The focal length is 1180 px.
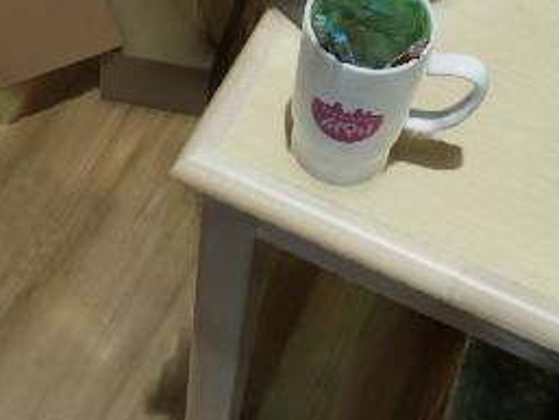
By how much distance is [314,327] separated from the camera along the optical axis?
1.650 meters

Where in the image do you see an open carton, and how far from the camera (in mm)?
(57,29), 1653 mm

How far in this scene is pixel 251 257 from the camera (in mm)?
971

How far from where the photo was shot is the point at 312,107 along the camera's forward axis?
2.592 ft

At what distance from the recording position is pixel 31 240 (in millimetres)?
1674

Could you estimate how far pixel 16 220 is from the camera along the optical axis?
66.42 inches

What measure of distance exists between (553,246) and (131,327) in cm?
87.5

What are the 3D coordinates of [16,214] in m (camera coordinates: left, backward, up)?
(0.380, -1.692, -0.006)

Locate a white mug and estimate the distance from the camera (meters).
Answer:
[349, 122], 0.782 meters

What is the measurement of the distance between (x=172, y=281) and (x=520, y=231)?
2.855 ft

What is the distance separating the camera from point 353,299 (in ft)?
5.501

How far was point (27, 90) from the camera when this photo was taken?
1.798 m

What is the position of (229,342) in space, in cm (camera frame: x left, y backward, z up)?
(4.8, -113.2, -12.5)

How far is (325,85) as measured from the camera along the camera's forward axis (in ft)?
2.491
